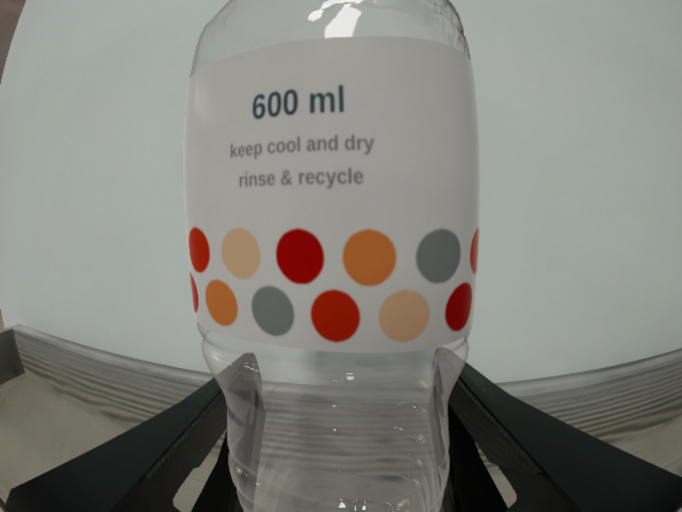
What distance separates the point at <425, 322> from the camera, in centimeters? 4.5 cm
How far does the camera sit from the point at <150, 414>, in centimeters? 16.8 cm
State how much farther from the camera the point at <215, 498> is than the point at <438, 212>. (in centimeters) 2.1 cm
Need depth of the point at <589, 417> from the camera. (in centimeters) 12.3 cm
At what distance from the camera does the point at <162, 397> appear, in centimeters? 16.3 cm
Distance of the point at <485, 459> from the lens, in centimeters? 13.5 cm
